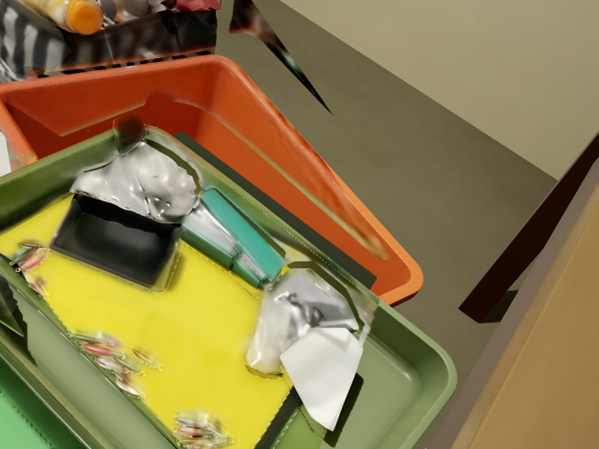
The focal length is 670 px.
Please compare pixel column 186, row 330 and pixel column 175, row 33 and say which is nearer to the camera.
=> Pixel column 186, row 330
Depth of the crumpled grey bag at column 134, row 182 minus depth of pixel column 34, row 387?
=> About 156 millimeters
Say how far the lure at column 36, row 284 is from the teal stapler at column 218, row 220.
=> About 161 millimeters
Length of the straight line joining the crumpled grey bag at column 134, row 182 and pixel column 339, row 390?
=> About 254 millimeters
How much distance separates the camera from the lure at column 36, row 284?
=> About 533 millimeters
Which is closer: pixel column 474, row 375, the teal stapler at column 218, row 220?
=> Pixel column 474, row 375
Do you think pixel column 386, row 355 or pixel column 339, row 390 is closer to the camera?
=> Pixel column 339, row 390
